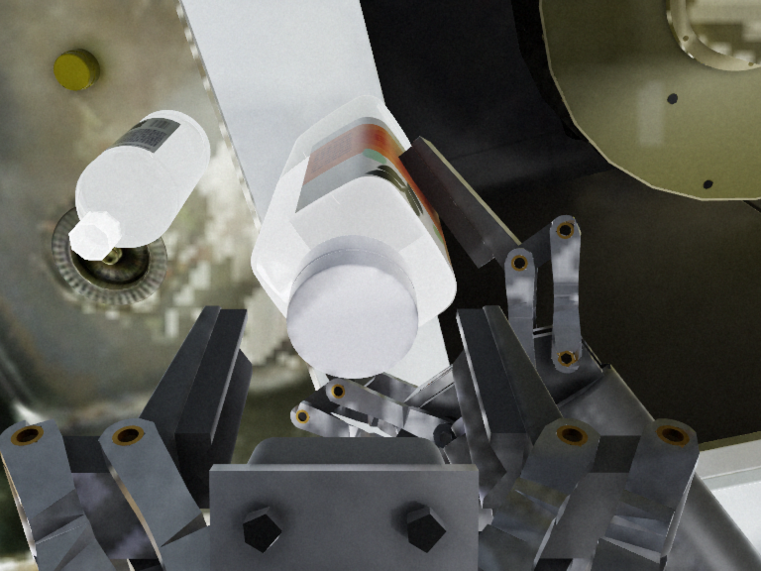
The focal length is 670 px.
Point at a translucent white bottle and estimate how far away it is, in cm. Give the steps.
Position in the image: (132, 167)
Endpoints: (104, 152), (170, 224)
Span in the image = √((170 - 104)² + (224 - 152)²) = 98 px
Actual span ≈ 6.3 cm
Distance from the camera = focal length · actual span / span in the image = 670 · 6.3 / 98 = 43.1 cm
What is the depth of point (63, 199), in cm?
60.0
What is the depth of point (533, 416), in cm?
14.3
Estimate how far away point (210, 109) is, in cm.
55.9
